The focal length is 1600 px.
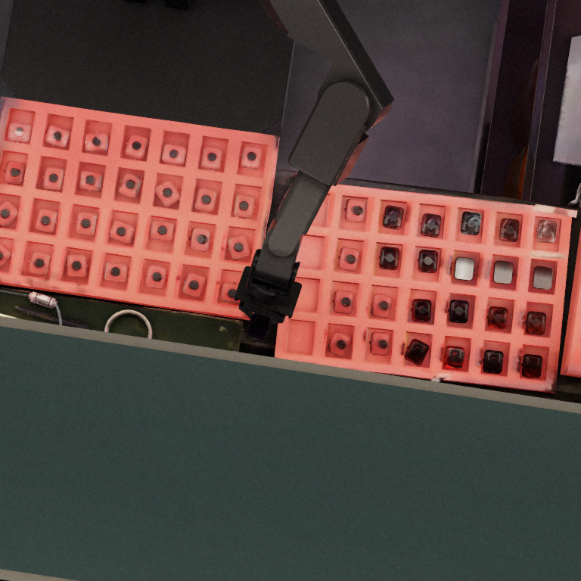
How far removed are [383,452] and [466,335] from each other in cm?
51.2

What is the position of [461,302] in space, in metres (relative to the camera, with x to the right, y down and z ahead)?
(0.304, 0.021, 2.847)

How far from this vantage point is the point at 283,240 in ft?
8.363

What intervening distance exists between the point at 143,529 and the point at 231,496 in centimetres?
13.9

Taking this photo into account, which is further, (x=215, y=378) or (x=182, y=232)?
(x=182, y=232)

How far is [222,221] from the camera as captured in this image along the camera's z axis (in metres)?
2.827

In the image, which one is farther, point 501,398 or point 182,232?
point 182,232

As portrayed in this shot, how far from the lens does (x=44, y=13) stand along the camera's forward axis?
3.414 m

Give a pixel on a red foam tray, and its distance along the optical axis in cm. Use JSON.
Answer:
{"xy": [231, 168], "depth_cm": 283.7}

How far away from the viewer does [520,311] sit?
284.5 cm

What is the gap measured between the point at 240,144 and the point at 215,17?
662 mm

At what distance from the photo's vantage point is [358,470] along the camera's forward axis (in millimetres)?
2382

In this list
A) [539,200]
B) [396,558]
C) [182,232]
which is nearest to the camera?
[396,558]

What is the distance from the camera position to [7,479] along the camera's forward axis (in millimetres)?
2372

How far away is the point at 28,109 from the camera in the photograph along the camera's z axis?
9.326ft

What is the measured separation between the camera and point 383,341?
283.7cm

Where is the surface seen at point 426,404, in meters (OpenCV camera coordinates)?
(0.204, 0.171, 2.394)

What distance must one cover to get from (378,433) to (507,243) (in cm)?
62.3
